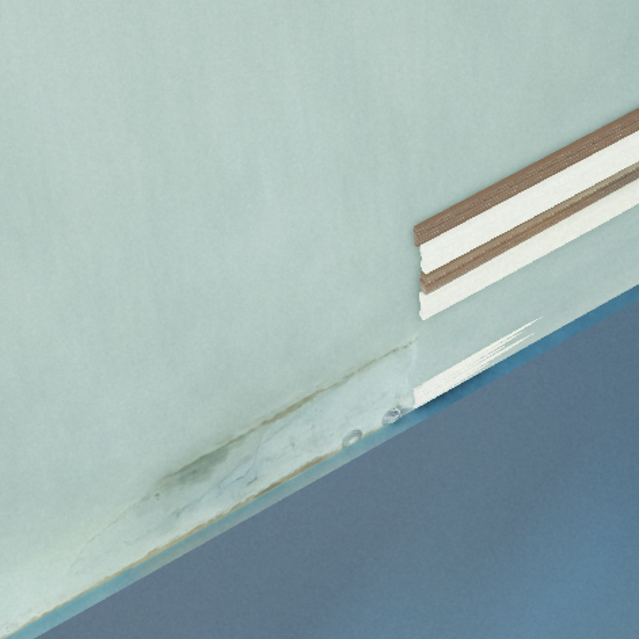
**In this picture, how far from the camera is the point at (x=460, y=263)?**
3.70 metres

**In this picture, how far from the camera is the point at (x=314, y=219)?**
3.48 metres

**In this picture, how far from the camera is the point at (x=167, y=471)?**
3.64 metres

**In this picture, how far from the camera is the point at (x=274, y=438)?**
3.73 metres

**In this picture, how far from the camera is the point at (x=75, y=528)?**
3.60 metres

**In this picture, how far from the camera is the point at (x=529, y=288)?**
3.84 metres

**Give me the range from the camera to the point at (x=109, y=4).**
3.05 metres

